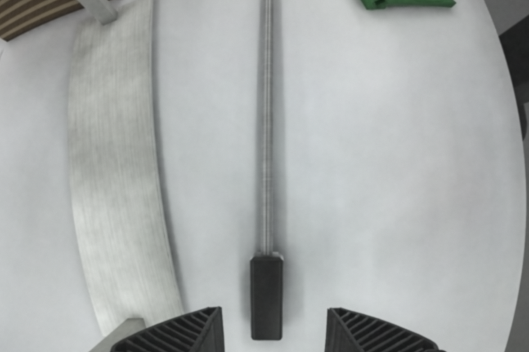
I need the offset from my fingertips to the metal rod along my own left/right, up/down and forward/back axes.
A. 2 mm left, 22 mm down, 29 mm forward
B. 2 mm left, 22 mm up, 29 mm forward
Answer: B
Compute the left/right, up/down and forward/back components of the move to the point at [418, 205], in the hand frame.
A. 86 mm right, 52 mm up, 46 mm forward
B. 86 mm left, 52 mm down, 46 mm forward
C. 86 mm left, 52 mm up, 46 mm forward
D. 86 mm right, 52 mm down, 46 mm forward
Answer: A
Tell me how to nudge the arm so it's aiming right at the point at [391, 146].
A. 68 mm left, 86 mm down
B. 68 mm right, 86 mm up
C. 68 mm right, 86 mm down
D. 68 mm left, 86 mm up
Answer: B
